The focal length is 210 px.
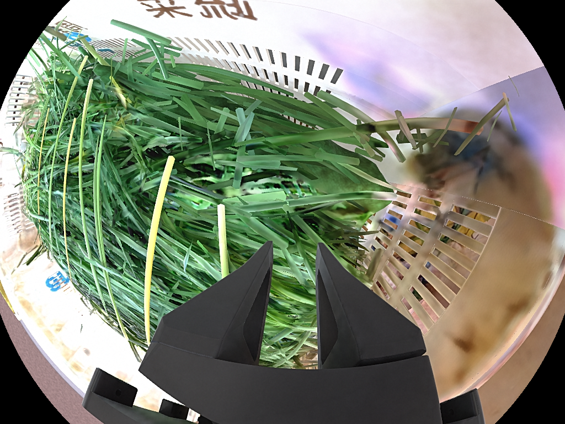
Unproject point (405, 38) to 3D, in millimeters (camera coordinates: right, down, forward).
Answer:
(59, -83, 62)

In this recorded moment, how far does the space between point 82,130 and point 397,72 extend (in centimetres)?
28.1

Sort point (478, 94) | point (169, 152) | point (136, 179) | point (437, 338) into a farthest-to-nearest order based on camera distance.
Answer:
1. point (169, 152)
2. point (136, 179)
3. point (437, 338)
4. point (478, 94)

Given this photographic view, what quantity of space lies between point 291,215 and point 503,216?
0.16 metres

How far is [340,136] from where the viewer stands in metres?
0.14

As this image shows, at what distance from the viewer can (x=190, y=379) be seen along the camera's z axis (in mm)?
31

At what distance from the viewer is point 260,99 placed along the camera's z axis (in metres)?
0.17

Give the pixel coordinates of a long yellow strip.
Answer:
[163,186]

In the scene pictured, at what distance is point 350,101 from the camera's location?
0.535 feet

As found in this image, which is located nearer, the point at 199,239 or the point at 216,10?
the point at 216,10

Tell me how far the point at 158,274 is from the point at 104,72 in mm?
231

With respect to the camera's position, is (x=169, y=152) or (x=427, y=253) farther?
(x=169, y=152)

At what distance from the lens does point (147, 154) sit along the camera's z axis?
0.535 ft

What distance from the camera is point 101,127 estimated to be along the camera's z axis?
0.525ft

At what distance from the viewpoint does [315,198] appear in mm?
172

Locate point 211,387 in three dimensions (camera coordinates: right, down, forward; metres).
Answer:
(-0.015, 0.037, 0.031)

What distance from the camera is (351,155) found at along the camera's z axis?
0.24 meters

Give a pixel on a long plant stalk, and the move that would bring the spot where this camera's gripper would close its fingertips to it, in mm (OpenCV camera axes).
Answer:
(222,224), offset (-49, -13, 25)

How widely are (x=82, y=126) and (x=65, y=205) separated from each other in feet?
0.38
